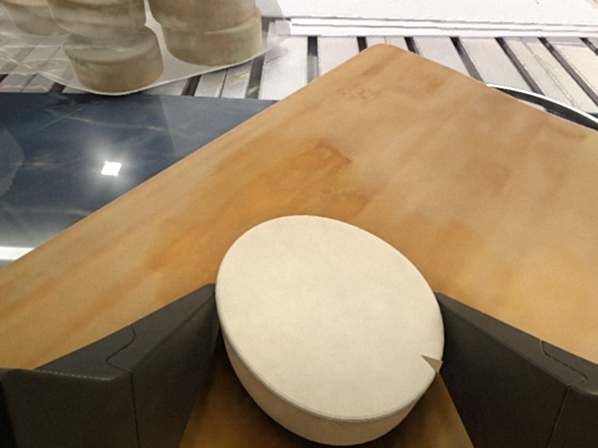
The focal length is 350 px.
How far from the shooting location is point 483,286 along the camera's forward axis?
12.6cm

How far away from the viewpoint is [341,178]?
15.6cm

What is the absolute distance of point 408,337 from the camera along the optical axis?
0.091 meters

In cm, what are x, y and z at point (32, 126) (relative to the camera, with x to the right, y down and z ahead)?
(-14.6, -5.4, 19.4)

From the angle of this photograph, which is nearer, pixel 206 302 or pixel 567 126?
pixel 206 302

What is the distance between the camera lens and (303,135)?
17.3cm

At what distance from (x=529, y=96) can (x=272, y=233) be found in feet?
0.684

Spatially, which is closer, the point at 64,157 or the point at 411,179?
the point at 411,179

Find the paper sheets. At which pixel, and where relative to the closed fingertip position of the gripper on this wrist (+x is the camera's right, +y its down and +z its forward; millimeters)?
(410, 32), offset (88, -185, 185)

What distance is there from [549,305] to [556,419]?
7.5cm

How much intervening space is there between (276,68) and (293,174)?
13.1cm

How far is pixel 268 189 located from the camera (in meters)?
0.149

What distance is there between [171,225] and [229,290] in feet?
0.167

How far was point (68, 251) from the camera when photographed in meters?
0.125

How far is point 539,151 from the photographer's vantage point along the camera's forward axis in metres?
0.176

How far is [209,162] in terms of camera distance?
0.516ft

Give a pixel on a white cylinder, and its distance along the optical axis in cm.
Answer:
(350, 299), 9.7 cm

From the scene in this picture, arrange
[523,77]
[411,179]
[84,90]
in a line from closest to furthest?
[411,179]
[84,90]
[523,77]

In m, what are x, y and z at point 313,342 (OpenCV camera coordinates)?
(0.004, 0.030, 0.089)
